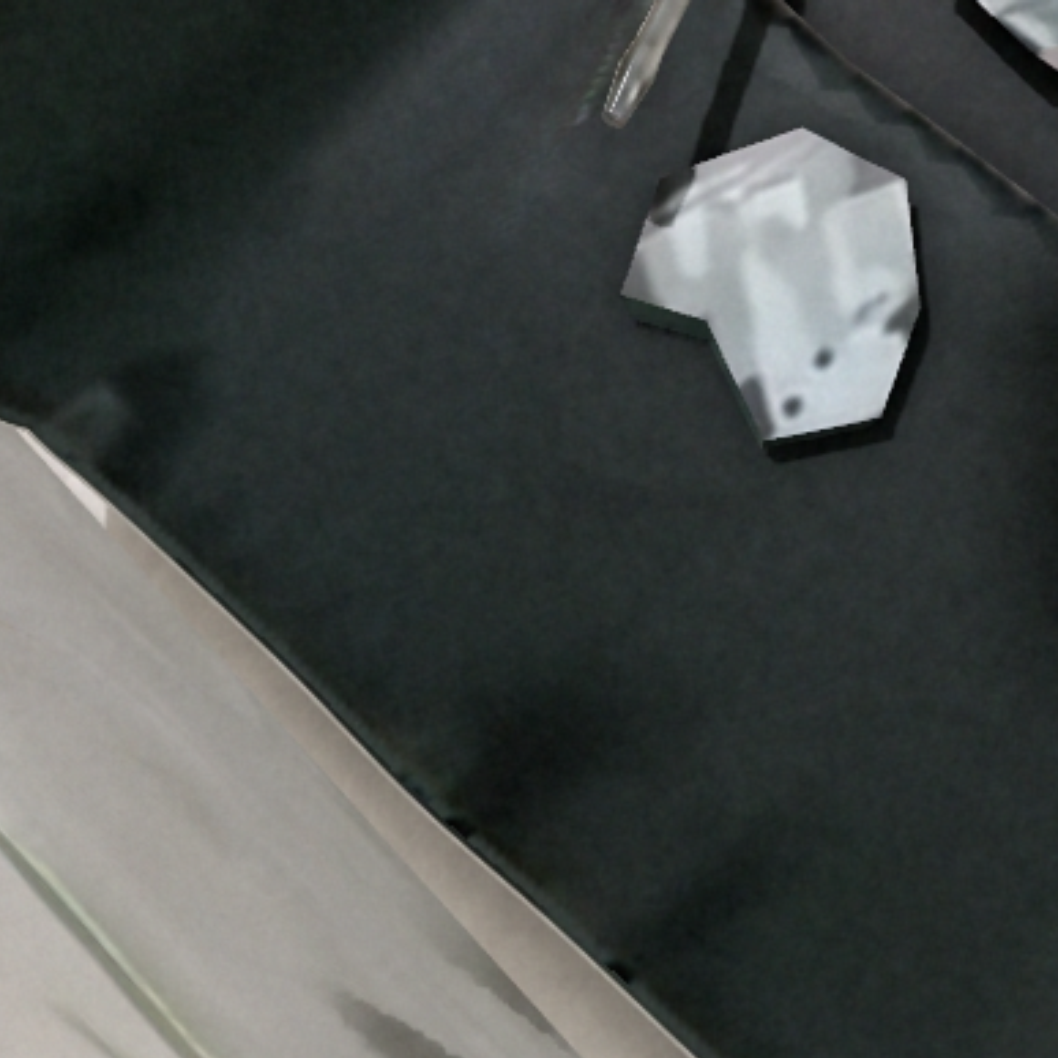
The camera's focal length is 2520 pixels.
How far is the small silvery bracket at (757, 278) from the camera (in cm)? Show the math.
Actual size ≈ 6.3 cm
Edge pixels: (640, 236), (909, 334)
Size in the image = √((909 − 640)² + (334 − 236)²) = 286 px
Distance from the camera = focal length × actual size ÷ size in the image = 2520 × 6.3 ÷ 286 = 55.5 cm
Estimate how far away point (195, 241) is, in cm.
56.0
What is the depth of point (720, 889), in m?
0.50
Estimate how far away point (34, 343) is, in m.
0.56
